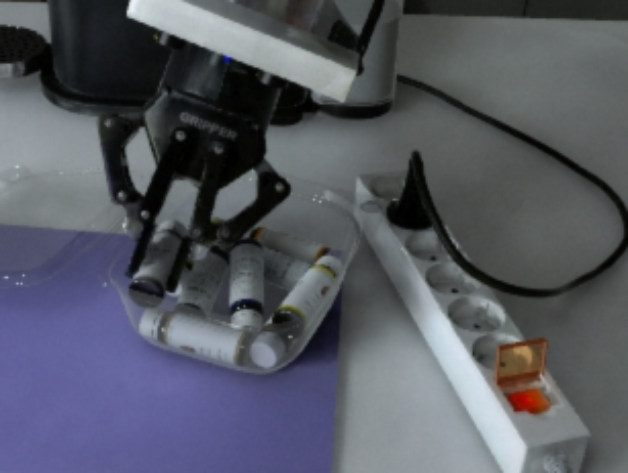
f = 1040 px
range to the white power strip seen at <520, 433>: 618 mm
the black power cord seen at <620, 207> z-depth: 897 mm
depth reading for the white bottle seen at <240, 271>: 742 mm
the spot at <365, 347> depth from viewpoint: 740 mm
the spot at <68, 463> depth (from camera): 632 mm
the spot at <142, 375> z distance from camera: 701 mm
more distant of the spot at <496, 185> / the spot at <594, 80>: the spot at <594, 80>
